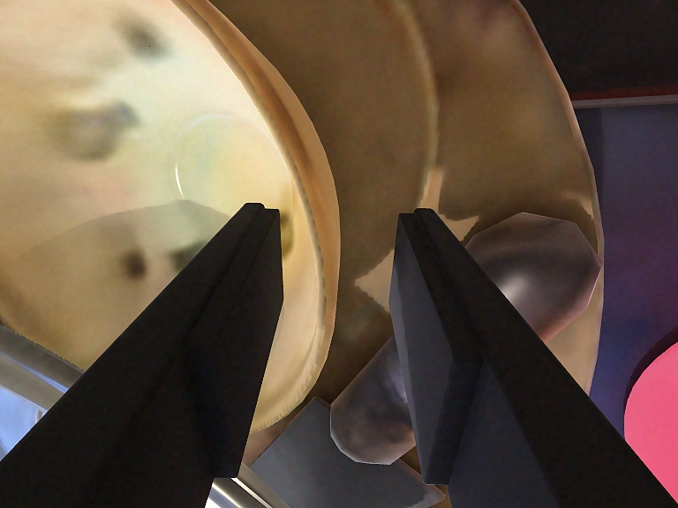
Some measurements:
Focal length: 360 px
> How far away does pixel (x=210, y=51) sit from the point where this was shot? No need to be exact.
Approximately 3 inches.
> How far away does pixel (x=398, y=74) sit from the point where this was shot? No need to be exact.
Approximately 4 inches.
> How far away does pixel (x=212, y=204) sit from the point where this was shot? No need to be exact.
Approximately 5 inches.
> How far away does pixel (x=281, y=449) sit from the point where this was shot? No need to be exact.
Approximately 7 inches.
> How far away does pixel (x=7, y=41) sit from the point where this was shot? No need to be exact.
Approximately 3 inches.
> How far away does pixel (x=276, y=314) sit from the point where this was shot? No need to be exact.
Approximately 3 inches.
